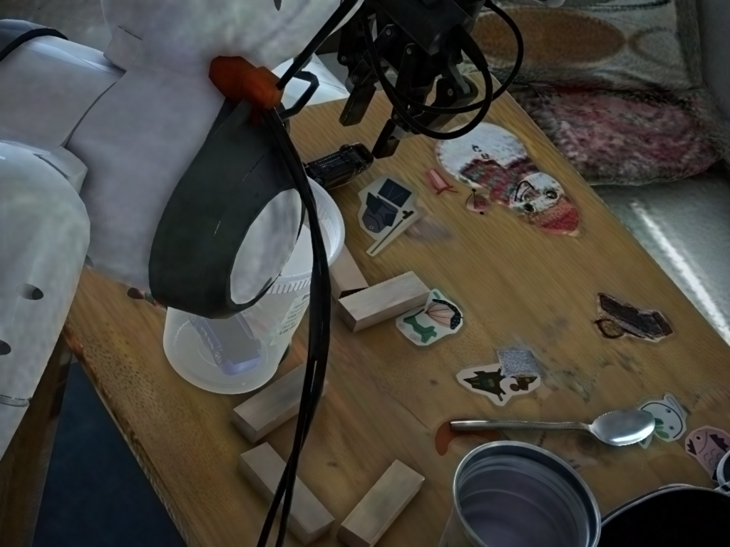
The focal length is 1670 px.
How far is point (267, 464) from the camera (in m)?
1.14
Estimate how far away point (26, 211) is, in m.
0.78
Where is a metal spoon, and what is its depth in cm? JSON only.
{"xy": [615, 424], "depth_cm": 126.4}
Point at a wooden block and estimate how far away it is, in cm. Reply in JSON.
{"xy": [412, 288], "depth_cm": 129.6}
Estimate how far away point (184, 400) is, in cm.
117.7
